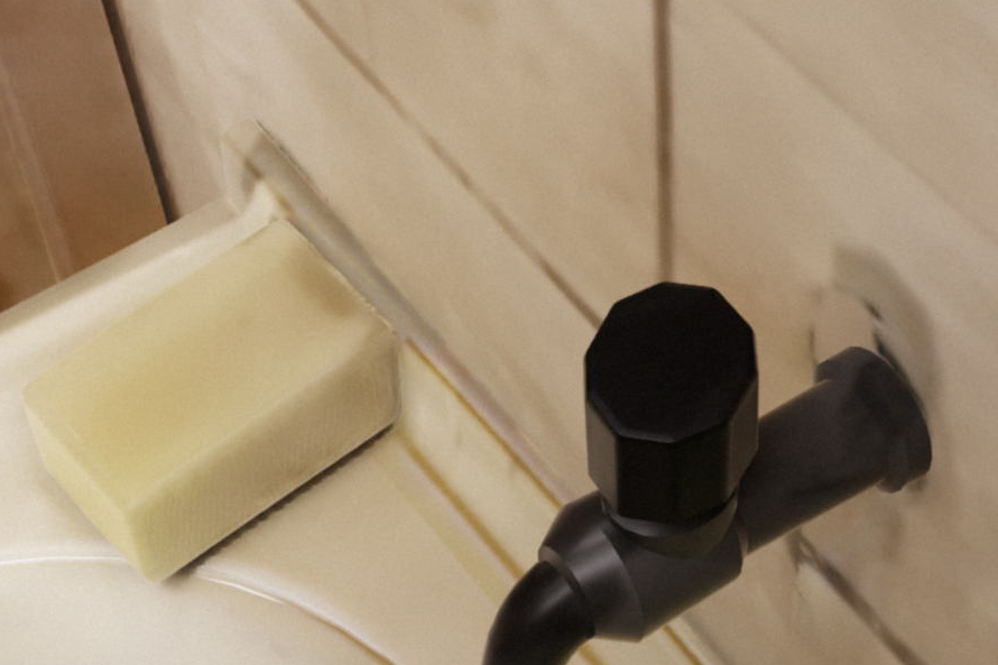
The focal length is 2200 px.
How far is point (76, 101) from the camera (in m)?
0.805
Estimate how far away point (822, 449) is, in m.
0.399
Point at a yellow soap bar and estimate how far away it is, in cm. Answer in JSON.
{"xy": [176, 381], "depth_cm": 63.9}
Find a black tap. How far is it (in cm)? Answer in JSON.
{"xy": [824, 424], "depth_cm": 40.1}
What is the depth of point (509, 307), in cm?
57.6
